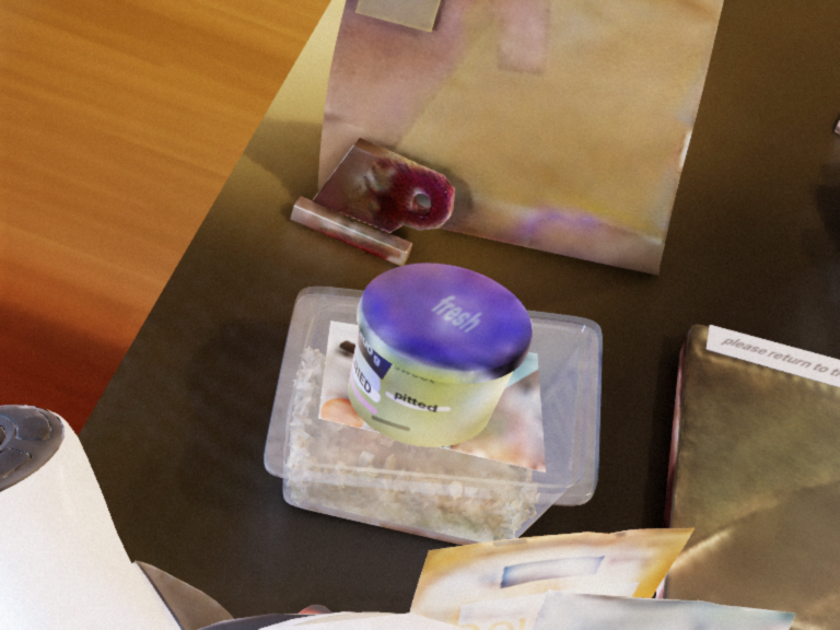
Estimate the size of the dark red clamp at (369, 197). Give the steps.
Physical size ~ 7.6 cm
Edges: (328, 179), (437, 228)
Size in pixels = sqrt((437 - 328)**2 + (228 - 179)**2) = 120 px
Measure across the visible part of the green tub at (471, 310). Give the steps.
Physical size ~ 9.5 cm
Edges: (360, 298), (530, 347)
Size in pixels = sqrt((530 - 360)**2 + (347 - 298)**2) = 177 px
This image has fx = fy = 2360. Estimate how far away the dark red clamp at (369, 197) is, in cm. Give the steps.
Depth = focal length * physical size / size in pixels = 2360 * 7.6 / 120 = 149.5 cm
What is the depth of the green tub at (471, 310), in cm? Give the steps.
Depth = focal length * physical size / size in pixels = 2360 * 9.5 / 177 = 126.7 cm
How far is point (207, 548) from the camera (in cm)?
127.0
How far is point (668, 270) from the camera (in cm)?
157.8
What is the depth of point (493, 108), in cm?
146.0
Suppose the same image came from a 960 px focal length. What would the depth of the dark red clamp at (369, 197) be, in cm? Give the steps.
Depth = focal length * physical size / size in pixels = 960 * 7.6 / 120 = 60.8 cm
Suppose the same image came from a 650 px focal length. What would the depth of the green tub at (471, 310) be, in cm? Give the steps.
Depth = focal length * physical size / size in pixels = 650 * 9.5 / 177 = 34.9 cm
